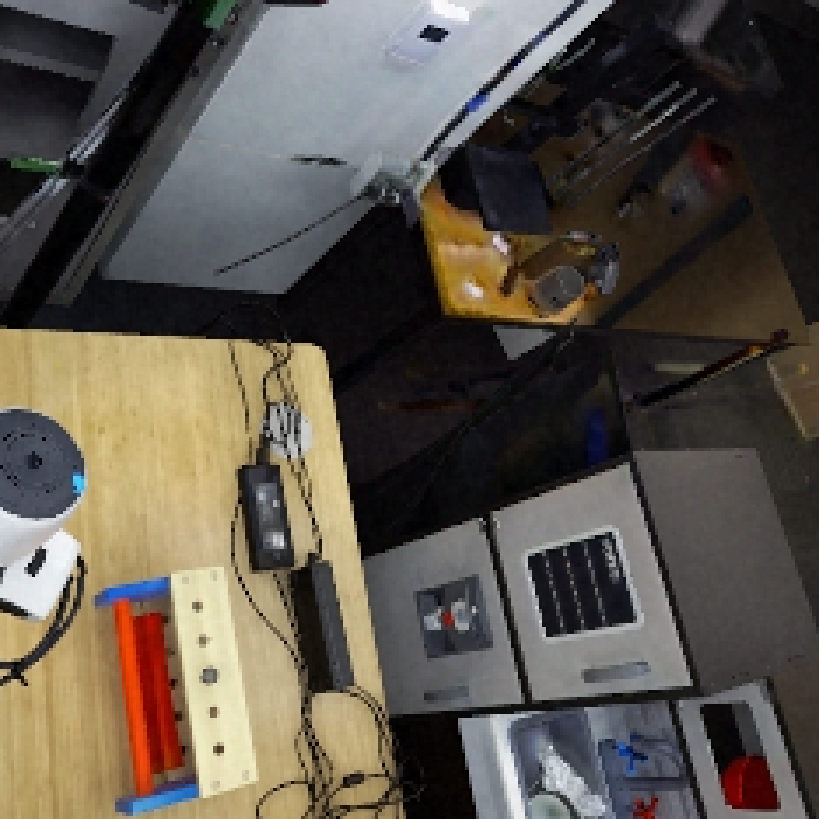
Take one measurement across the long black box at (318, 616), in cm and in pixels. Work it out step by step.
True span ≈ 17.4 cm
Edges: (308, 563), (334, 692)
Span in pixels = √((334 - 308)² + (692 - 563)²) = 132 px
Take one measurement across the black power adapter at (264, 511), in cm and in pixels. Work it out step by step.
True span ≈ 15.1 cm
Edges: (258, 466), (272, 569)
Span in pixels = √((272 - 258)² + (569 - 466)²) = 104 px
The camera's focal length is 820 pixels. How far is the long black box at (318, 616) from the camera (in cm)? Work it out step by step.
Distance from the camera = focal length · true span / span in pixels = 820 · 17.4 / 132 = 108.1 cm
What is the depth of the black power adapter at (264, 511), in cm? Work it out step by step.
Distance from the camera = focal length · true span / span in pixels = 820 · 15.1 / 104 = 119.1 cm
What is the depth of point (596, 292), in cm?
203.7
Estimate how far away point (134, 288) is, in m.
2.130
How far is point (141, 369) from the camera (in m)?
1.183
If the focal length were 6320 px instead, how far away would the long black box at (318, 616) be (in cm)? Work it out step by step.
Distance from the camera = focal length · true span / span in pixels = 6320 · 17.4 / 132 = 833.1 cm
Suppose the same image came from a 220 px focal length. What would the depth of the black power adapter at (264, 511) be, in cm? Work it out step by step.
Distance from the camera = focal length · true span / span in pixels = 220 · 15.1 / 104 = 31.9 cm
